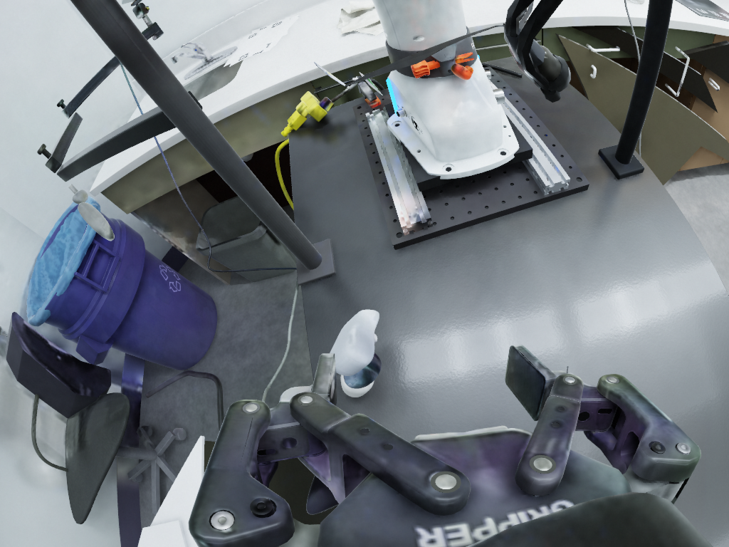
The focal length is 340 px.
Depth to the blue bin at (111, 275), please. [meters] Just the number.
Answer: 0.950
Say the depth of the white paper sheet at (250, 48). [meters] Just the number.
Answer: 0.934
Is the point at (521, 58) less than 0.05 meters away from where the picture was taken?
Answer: No
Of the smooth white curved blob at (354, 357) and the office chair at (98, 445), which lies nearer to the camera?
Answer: smooth white curved blob
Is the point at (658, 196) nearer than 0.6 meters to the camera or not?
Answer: Yes
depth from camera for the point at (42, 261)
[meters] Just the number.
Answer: 1.000
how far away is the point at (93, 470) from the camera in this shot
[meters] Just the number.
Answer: 0.825
